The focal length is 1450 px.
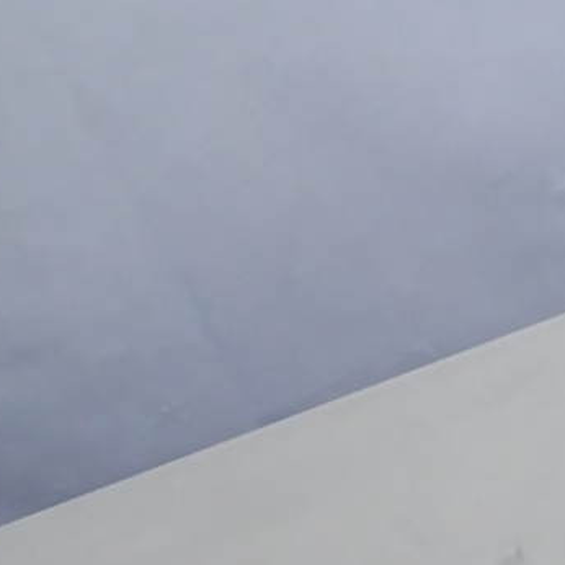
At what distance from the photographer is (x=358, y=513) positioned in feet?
1.920

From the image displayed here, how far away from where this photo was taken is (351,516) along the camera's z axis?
0.585m

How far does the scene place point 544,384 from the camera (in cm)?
61.3

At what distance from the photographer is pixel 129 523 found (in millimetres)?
669

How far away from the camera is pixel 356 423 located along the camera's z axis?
25.90 inches

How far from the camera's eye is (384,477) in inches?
23.71

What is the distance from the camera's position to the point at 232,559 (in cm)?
59.7

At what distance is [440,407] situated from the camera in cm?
63.6

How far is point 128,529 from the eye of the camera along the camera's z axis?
664 millimetres

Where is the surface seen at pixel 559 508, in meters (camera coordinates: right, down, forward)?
(0.100, 0.082, 0.525)
